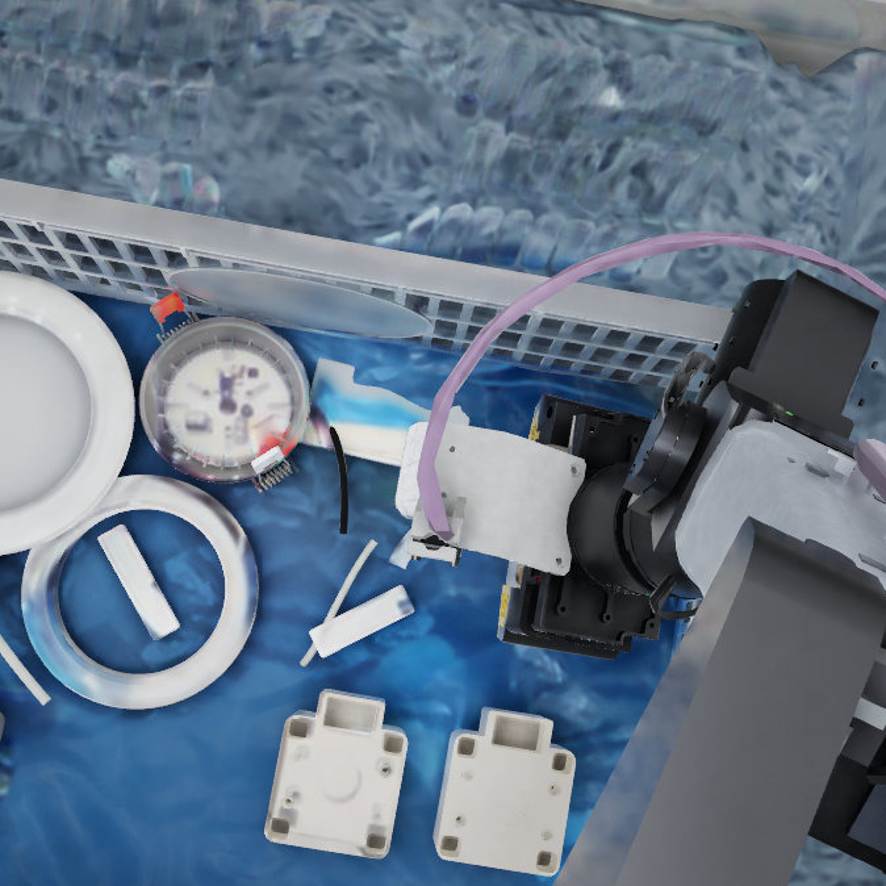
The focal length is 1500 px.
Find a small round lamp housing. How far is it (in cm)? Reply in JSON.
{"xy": [212, 402], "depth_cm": 79.7}
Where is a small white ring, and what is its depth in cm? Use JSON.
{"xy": [47, 615], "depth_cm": 77.0}
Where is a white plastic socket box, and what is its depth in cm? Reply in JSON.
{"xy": [341, 770], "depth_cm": 72.9}
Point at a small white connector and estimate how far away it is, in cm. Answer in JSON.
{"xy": [383, 611], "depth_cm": 78.9}
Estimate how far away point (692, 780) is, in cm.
27.2
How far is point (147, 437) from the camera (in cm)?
77.6
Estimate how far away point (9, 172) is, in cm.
80.9
